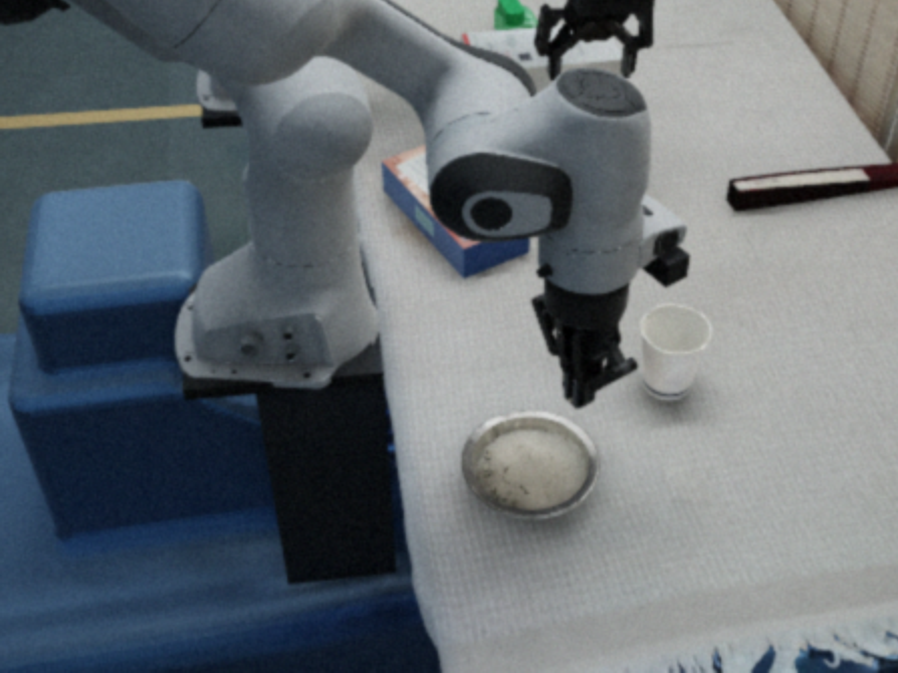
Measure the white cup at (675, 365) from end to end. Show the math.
Physical size ≈ 10.0 cm
Endpoints: (675, 305), (675, 399)
Size in the image = 399 - 305 = 94 px
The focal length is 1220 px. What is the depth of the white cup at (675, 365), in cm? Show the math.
Depth = focal length * physical size / size in the image = 1220 * 10.0 / 94 = 129.8 cm
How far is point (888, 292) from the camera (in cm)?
145.2
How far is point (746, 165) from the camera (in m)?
1.629
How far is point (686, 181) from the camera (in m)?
1.599
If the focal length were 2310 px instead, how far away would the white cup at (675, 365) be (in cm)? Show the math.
Depth = focal length * physical size / size in the image = 2310 * 10.0 / 94 = 245.7 cm
